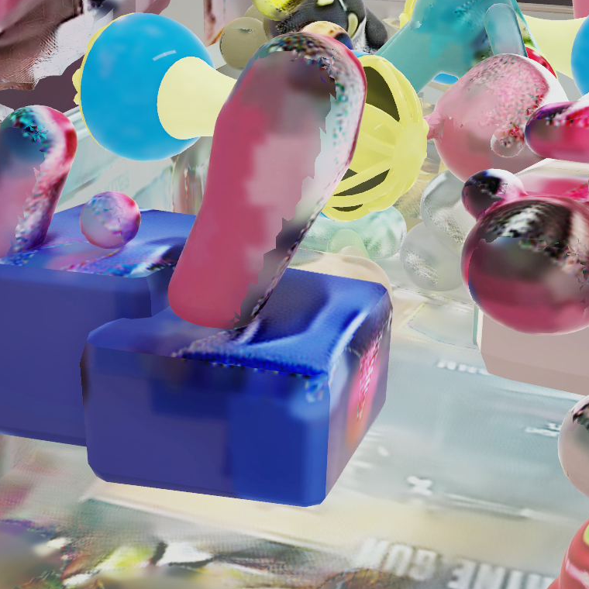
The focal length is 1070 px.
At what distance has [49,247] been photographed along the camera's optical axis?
0.815 ft

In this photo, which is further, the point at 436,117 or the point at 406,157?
the point at 436,117

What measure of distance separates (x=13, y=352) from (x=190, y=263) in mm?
50

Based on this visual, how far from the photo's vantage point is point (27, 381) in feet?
0.824

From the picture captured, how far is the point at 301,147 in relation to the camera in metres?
0.217

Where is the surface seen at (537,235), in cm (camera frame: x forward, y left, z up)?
(23.0, -5.2, 1.3)

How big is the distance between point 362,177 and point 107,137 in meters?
0.129

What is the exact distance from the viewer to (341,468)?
24.5 centimetres

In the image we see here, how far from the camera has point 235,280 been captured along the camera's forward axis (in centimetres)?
22.9

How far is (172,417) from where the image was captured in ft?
0.764

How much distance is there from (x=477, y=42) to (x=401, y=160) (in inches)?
5.23

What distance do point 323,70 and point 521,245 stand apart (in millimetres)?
57

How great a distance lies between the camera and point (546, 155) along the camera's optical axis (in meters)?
0.271

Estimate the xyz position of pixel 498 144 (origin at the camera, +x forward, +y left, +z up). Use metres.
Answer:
(0.406, -0.077, 0.057)

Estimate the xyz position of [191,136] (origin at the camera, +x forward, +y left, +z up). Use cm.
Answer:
(44.9, 4.3, 6.6)

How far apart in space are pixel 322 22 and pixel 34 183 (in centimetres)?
39.1

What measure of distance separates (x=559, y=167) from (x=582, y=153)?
0.016 metres

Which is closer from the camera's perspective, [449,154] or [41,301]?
[41,301]

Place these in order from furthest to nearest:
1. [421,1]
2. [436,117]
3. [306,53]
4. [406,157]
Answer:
[421,1] → [436,117] → [406,157] → [306,53]

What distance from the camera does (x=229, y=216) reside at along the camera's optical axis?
0.226 m

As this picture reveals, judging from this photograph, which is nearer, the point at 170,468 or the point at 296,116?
the point at 296,116

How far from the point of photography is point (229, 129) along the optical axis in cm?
22.2

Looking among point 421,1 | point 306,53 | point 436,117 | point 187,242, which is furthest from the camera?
point 421,1
